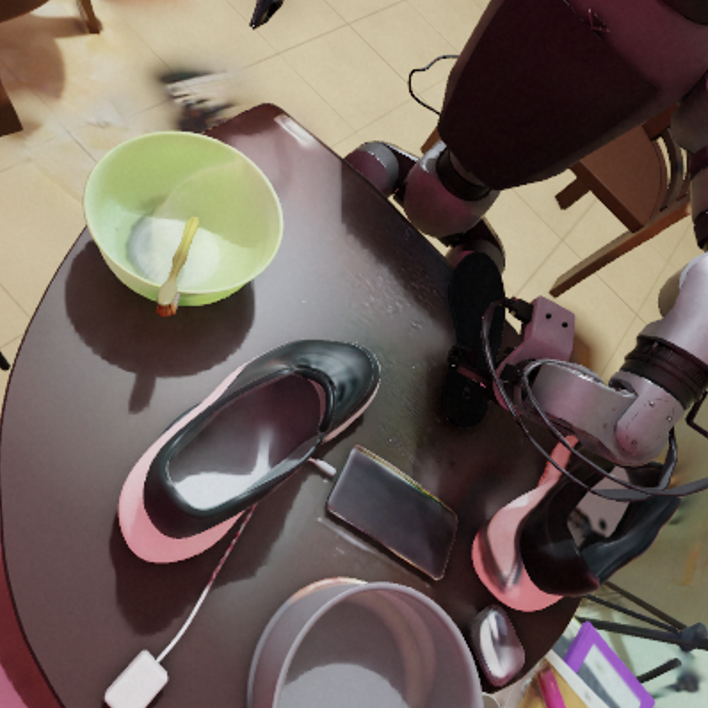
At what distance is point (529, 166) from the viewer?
602mm

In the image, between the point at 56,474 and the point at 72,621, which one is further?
the point at 56,474

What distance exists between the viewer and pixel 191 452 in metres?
0.434

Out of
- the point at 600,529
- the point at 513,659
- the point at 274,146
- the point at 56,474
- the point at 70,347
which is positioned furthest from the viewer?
the point at 274,146

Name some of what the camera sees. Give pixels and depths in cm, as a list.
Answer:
- green bowl (162,180): 52.9 cm
- black sneaker (260,408): 48.4 cm
- pot (358,698): 46.4 cm
- black smartphone (402,509): 53.3 cm

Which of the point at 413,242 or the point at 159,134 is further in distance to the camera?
the point at 413,242

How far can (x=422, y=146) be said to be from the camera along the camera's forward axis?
1.794 meters

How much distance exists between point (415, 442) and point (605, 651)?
2.526ft

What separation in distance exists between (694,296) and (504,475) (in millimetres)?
288

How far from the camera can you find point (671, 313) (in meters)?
0.429

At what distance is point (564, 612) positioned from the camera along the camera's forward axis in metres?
0.580

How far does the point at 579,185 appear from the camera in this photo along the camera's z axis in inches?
76.89

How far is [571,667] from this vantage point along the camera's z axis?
38.81 inches

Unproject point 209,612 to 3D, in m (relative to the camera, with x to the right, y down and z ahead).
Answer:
(-0.131, 0.227, 0.440)

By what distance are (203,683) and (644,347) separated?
1.543 feet

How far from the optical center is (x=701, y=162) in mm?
454

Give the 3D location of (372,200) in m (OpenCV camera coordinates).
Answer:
(0.022, -0.219, 0.680)

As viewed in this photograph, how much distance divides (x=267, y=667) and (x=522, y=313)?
0.392 metres
